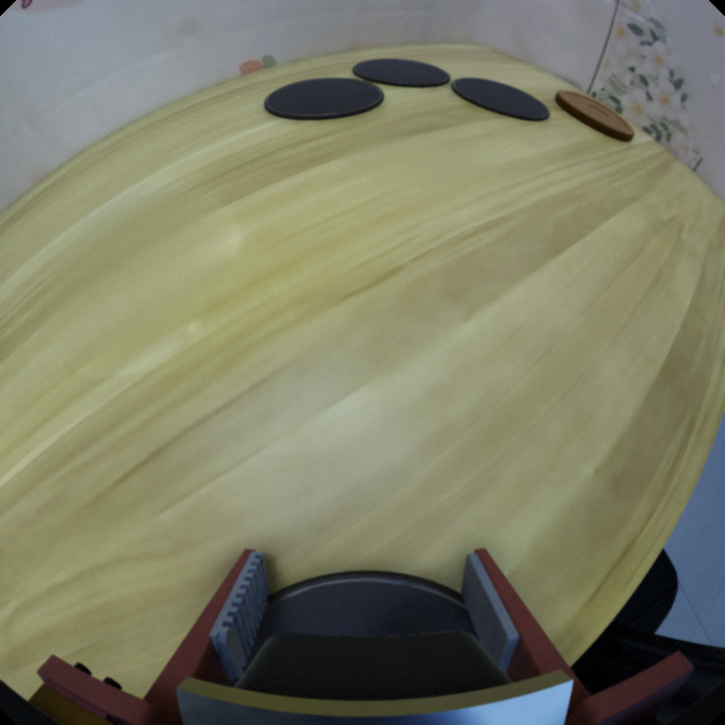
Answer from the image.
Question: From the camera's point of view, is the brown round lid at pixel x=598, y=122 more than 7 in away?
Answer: Yes.

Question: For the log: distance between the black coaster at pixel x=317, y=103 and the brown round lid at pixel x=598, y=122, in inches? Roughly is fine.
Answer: Approximately 12 in.

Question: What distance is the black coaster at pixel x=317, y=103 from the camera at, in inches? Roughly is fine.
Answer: Approximately 9 in.

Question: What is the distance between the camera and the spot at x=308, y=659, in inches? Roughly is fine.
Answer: Approximately 1 in.

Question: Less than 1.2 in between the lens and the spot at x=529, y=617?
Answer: No.

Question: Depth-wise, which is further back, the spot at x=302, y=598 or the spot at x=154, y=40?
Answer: The spot at x=154, y=40.

